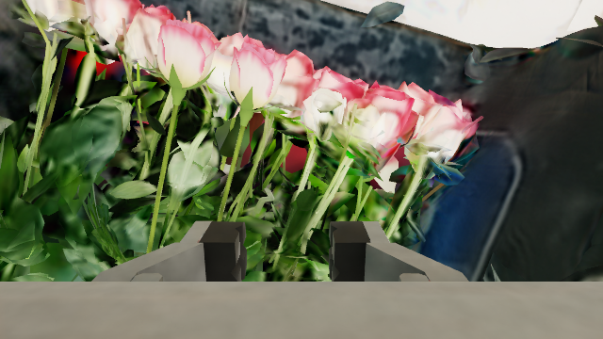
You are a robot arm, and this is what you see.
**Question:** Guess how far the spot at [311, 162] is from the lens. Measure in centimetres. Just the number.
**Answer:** 29.9

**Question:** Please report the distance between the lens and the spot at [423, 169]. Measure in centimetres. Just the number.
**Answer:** 31.0

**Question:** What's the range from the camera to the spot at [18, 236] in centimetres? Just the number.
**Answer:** 27.3

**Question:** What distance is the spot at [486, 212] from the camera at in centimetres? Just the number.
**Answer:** 27.5

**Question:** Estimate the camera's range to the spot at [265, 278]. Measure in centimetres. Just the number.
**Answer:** 30.7

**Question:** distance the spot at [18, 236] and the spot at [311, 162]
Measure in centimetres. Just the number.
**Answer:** 23.7

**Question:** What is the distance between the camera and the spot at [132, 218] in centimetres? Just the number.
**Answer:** 32.5

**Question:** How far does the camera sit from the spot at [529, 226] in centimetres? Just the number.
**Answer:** 22.3

